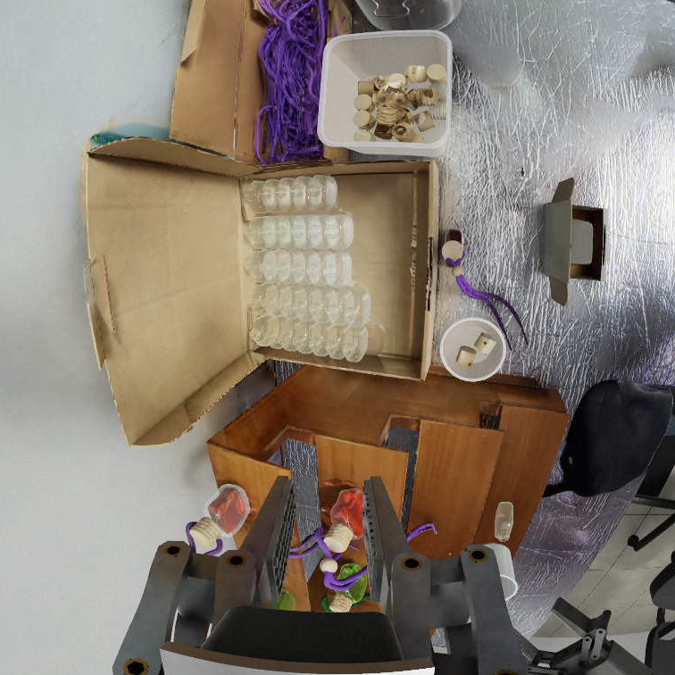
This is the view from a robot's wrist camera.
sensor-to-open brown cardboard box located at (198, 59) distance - 23 centimetres
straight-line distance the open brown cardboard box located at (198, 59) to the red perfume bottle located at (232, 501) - 38 centimetres
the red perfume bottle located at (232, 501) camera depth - 23 centimetres
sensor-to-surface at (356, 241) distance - 37 centimetres
